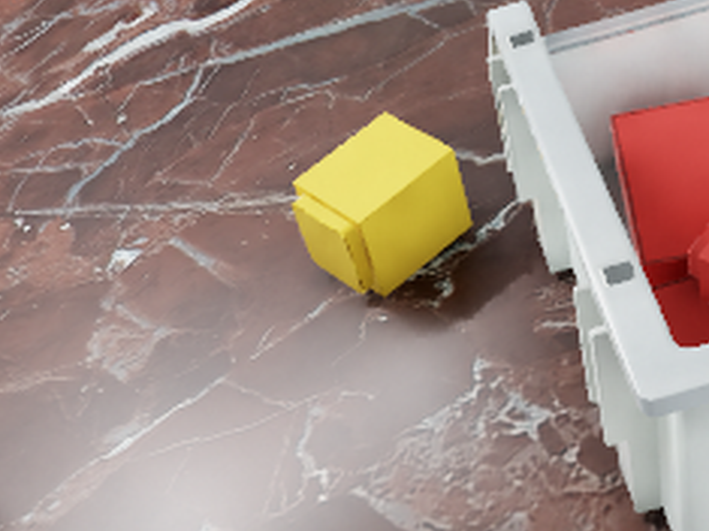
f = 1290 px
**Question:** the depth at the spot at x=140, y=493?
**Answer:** The distance from the camera to the spot at x=140, y=493 is 36.4 centimetres.

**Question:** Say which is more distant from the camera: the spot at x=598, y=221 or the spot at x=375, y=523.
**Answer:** In terms of distance to the camera, between the spot at x=598, y=221 and the spot at x=375, y=523 the larger belongs to the spot at x=375, y=523.

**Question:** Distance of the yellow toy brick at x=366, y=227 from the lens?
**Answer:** Relative to the camera, the yellow toy brick at x=366, y=227 sits at a depth of 37.5 centimetres.

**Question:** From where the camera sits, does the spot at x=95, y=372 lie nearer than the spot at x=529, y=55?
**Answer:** Nope.

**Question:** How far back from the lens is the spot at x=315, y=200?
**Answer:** The distance from the camera to the spot at x=315, y=200 is 38.8 centimetres.

